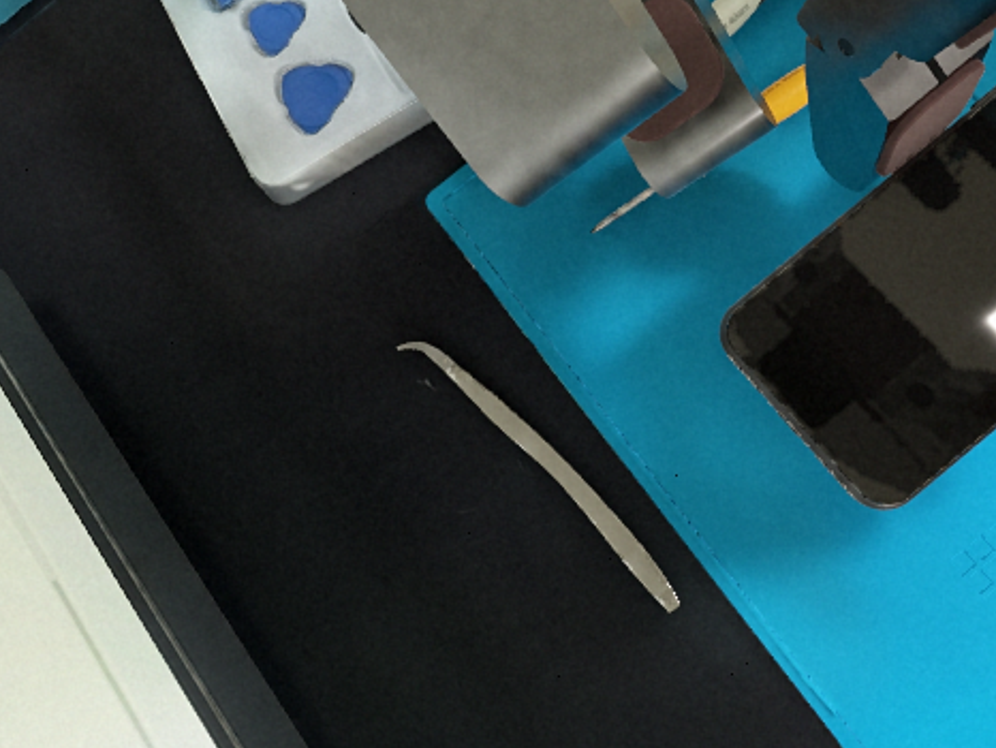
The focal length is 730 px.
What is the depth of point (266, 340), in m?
0.298
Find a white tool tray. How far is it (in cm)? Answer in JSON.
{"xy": [242, 78], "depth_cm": 29.7}
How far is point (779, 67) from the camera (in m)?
0.286
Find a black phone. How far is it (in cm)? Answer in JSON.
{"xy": [960, 351], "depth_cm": 19.0}
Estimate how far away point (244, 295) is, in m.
0.302
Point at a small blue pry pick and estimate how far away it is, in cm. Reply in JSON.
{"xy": [268, 20], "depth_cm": 30.0}
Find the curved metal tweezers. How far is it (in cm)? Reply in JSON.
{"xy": [655, 586], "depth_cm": 26.3}
